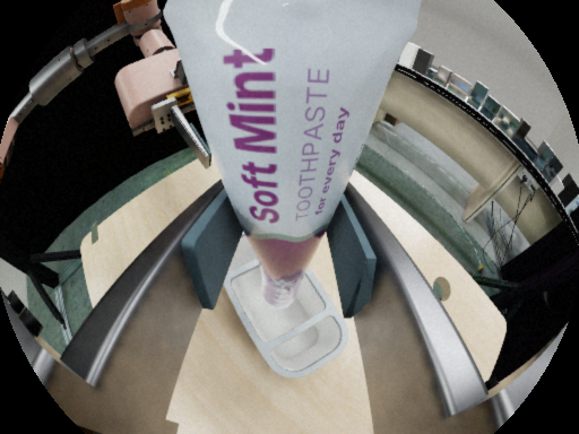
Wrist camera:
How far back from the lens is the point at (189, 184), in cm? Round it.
About 38 cm
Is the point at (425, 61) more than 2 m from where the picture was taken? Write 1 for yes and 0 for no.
0
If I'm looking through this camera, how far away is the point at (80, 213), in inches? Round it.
About 38 in
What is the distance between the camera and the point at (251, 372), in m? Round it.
About 0.22 m
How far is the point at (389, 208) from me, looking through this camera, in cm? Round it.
About 38 cm
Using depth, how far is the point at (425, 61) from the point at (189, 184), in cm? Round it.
About 150 cm
